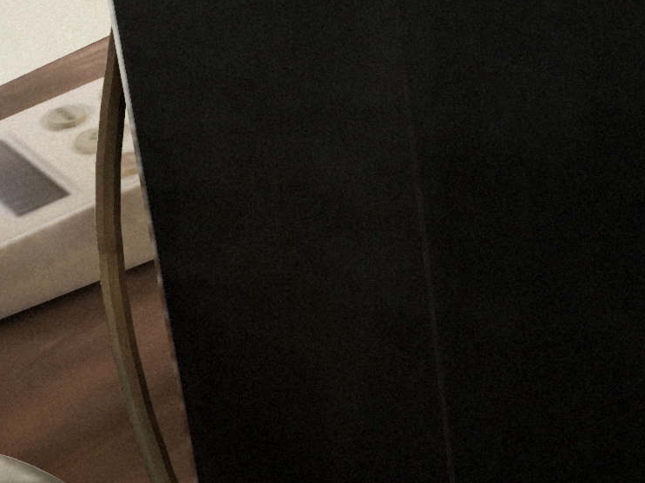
[request] the depth at the spot at pixel (635, 332)?
[reply] Roughly 11.8 in
[request] Guess how far the spot at pixel (560, 42) is from the lens.
[reply] Roughly 11.3 in
[request] hey which is further back, the spot at pixel (543, 269) or the spot at pixel (231, 280)
[reply] The spot at pixel (231, 280)
